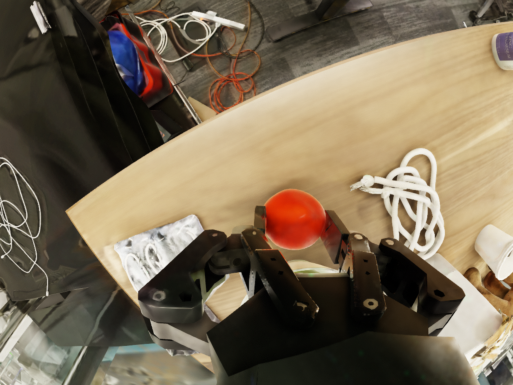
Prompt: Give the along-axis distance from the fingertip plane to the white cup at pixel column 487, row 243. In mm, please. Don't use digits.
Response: Twenty-six millimetres.

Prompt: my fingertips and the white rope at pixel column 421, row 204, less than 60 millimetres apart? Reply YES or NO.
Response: NO.

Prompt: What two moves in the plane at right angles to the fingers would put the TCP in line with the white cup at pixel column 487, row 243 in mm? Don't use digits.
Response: Two hundred eighty-eight millimetres to the right, sixty-two millimetres down.

